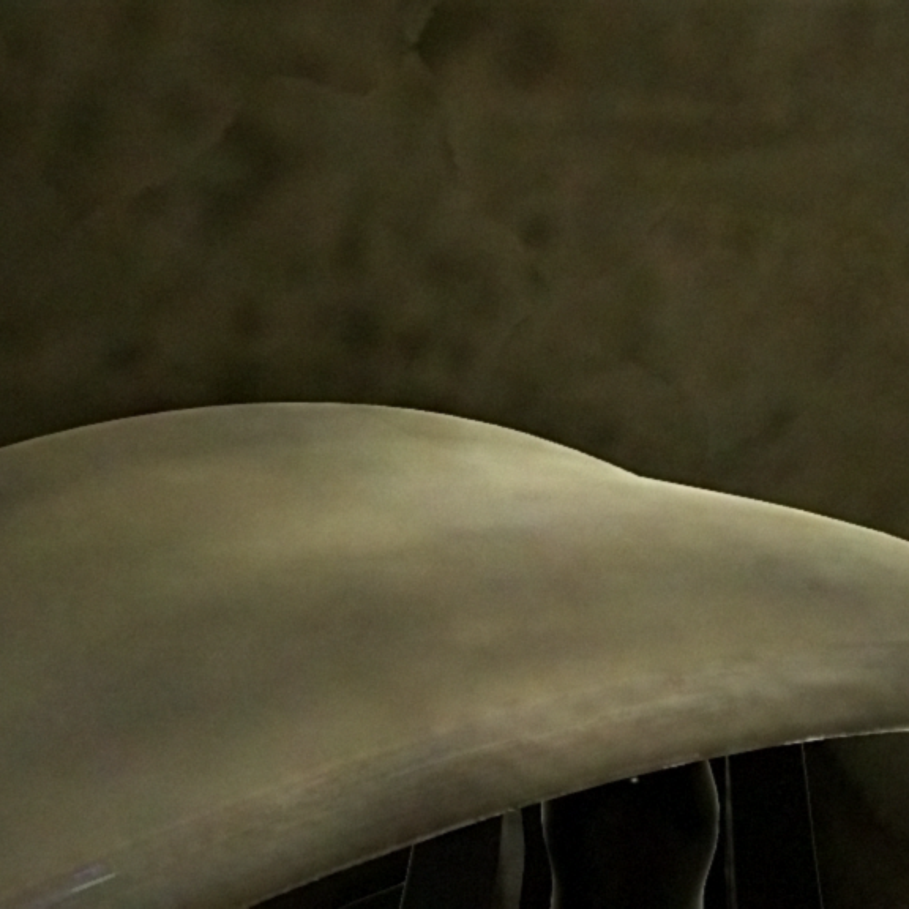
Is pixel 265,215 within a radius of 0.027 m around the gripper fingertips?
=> no
